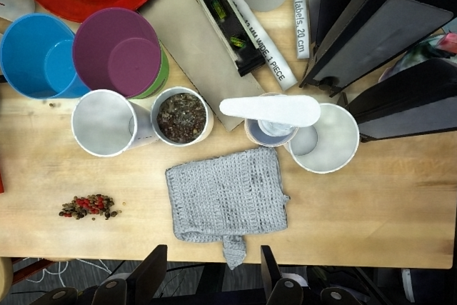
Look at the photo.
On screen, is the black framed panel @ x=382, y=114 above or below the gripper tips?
above
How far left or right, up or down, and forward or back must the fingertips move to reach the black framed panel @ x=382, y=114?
right: 0.163 metres, up: 0.117 metres, forward: 0.038 metres
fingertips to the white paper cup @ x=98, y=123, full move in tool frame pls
left: 0.172 metres, up: 0.119 metres, forward: 0.096 metres
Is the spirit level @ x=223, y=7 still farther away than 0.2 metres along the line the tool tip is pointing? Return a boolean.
false
